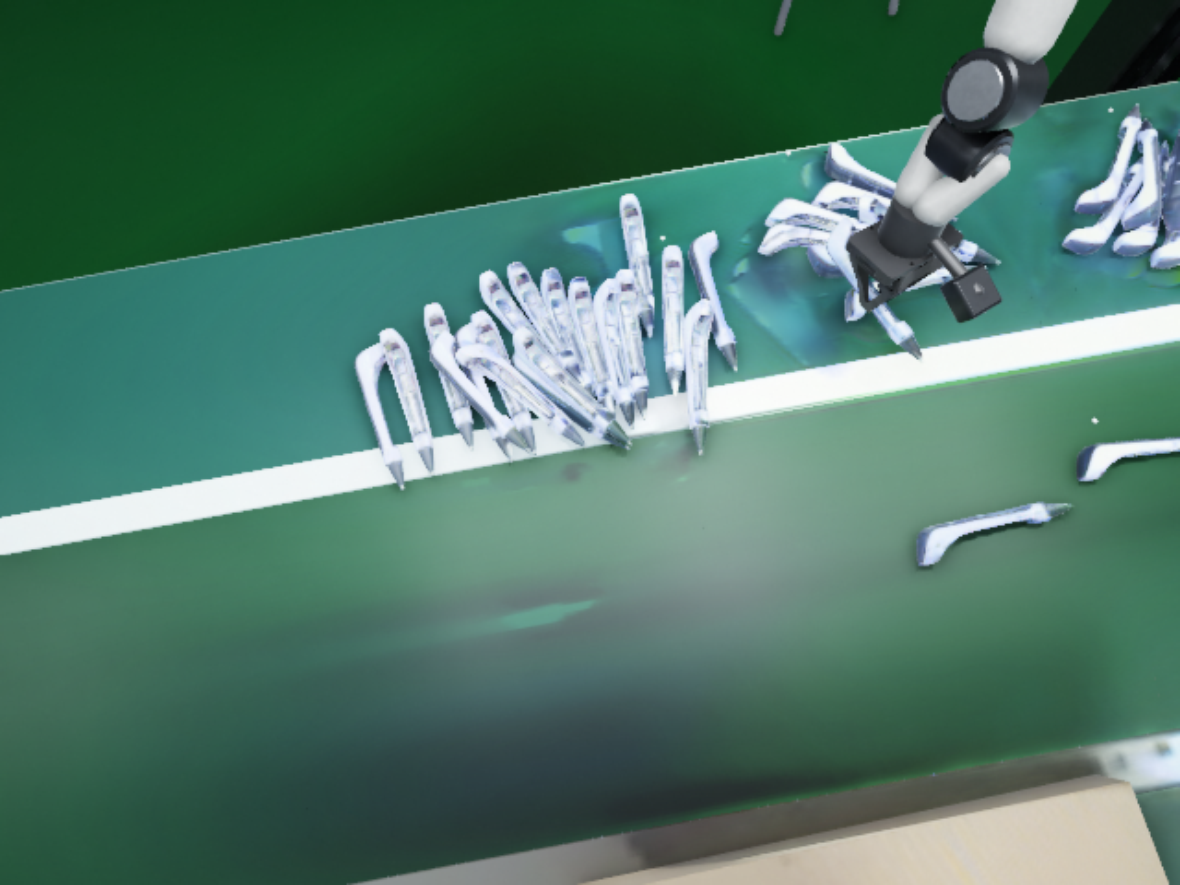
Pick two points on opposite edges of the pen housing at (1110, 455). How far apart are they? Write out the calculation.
Physical span ≈ 9.9 cm
Endpoints: (1077, 467), (1164, 438)
Apparent span = √((1164 - 1077)² + (467 - 438)²) = 92 px
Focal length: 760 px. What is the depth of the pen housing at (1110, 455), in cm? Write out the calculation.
Distance from the camera = focal length × physical span / apparent span = 760 × 9.9 / 92 = 81.8 cm
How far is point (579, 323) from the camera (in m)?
0.92
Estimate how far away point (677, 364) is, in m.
0.89
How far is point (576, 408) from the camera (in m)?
0.87
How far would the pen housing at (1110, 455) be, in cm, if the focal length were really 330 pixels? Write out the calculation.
Distance from the camera = focal length × physical span / apparent span = 330 × 9.9 / 92 = 35.5 cm
